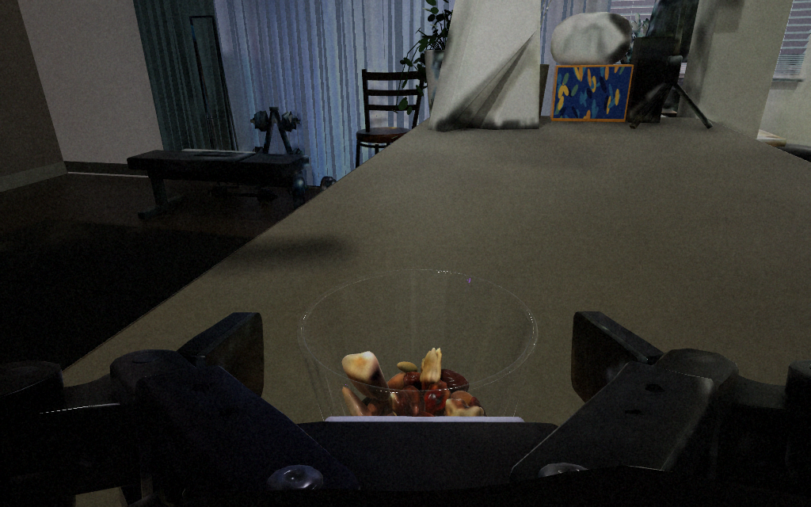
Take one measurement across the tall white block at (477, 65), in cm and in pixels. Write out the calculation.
True span ≈ 19.2 cm
Opposite edges: (441, 65), (539, 66)
Apparent span = √((539 − 441)² + (66 − 65)²) = 98 px
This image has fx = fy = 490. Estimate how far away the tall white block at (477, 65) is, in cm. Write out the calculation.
Depth = focal length × true span ÷ apparent span = 490 × 19.2 ÷ 98 = 96.0 cm
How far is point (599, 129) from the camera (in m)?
1.003
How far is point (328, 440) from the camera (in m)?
0.065
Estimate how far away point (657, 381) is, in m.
0.067
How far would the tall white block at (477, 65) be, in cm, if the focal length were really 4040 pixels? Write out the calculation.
Depth = focal length × true span ÷ apparent span = 4040 × 19.2 ÷ 98 = 791.5 cm
